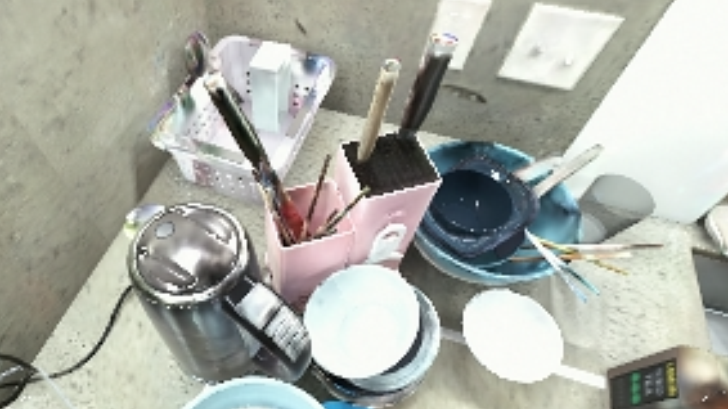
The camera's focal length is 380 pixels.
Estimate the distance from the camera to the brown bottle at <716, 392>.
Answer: about 468 mm
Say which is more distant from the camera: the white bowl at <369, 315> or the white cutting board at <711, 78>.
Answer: the white cutting board
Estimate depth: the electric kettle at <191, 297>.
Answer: about 313 mm
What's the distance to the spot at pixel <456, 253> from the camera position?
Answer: about 576 mm
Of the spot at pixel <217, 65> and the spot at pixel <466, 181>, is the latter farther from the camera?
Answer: no
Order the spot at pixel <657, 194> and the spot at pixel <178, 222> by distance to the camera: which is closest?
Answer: the spot at pixel <178, 222>
